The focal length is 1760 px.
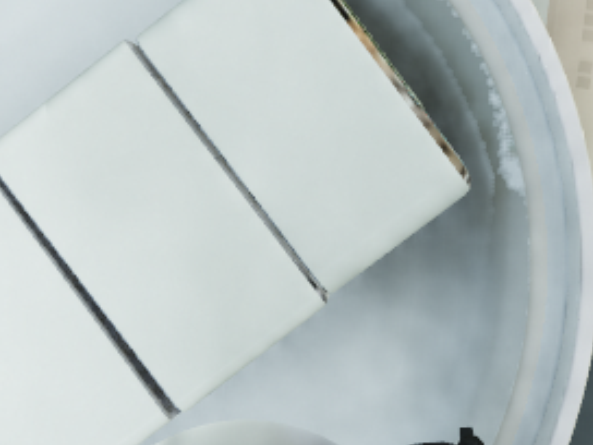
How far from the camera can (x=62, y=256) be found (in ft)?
0.646

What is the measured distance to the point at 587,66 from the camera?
0.245 metres

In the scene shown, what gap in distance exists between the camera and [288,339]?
23.9cm

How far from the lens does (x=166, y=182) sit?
0.643ft

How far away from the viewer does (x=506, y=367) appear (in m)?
0.207

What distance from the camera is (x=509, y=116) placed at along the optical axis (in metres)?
0.196

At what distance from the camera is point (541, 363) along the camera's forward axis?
0.639ft

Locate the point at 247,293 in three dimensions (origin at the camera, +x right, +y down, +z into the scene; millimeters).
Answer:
(-5, 8, 195)

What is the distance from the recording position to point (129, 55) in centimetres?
19.6

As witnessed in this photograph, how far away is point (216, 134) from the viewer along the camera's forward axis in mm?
196
